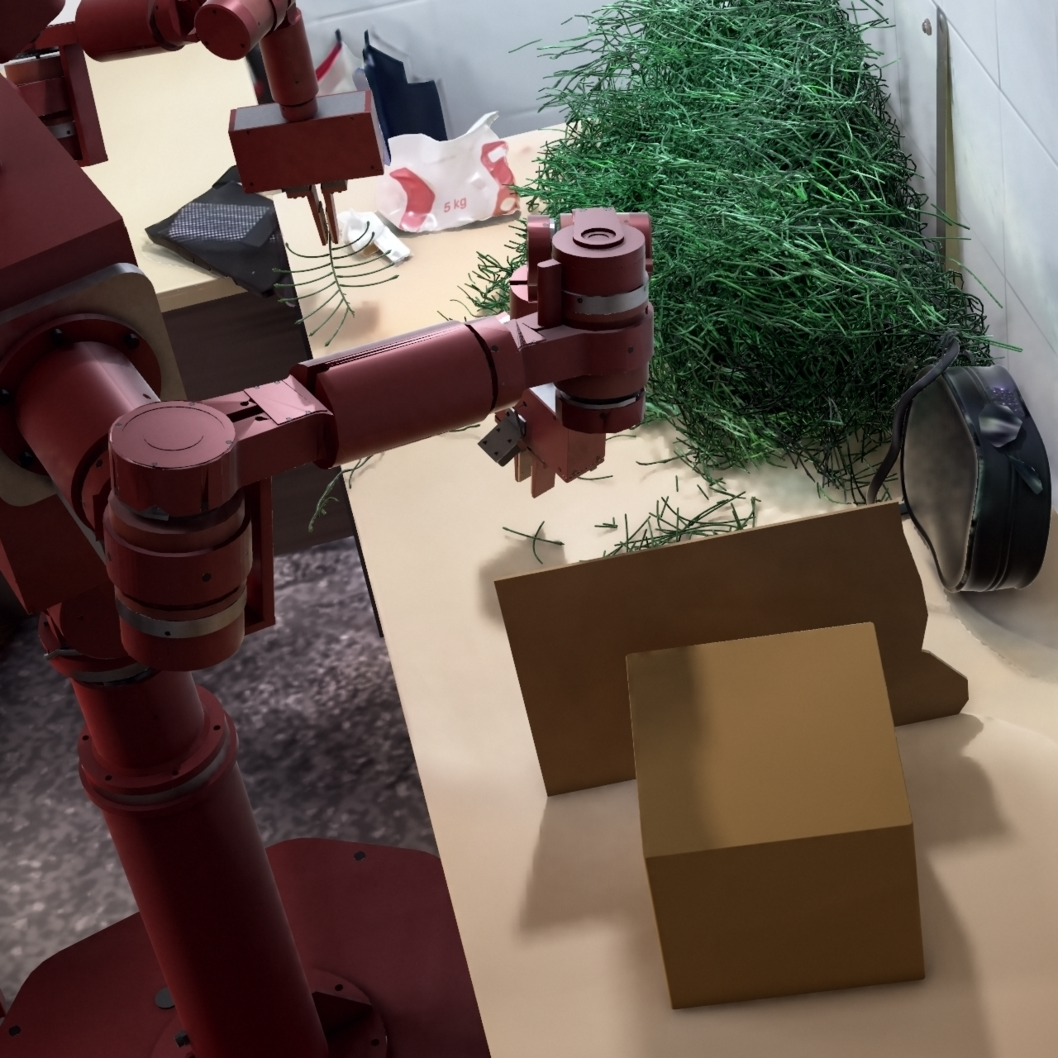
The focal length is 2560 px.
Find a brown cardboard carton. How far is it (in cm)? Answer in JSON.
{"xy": [743, 883], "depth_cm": 181.6}
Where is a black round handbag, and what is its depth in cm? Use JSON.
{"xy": [998, 517], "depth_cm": 210.6}
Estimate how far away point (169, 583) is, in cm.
166.4
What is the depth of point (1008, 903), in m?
1.934
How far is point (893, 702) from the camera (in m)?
2.079
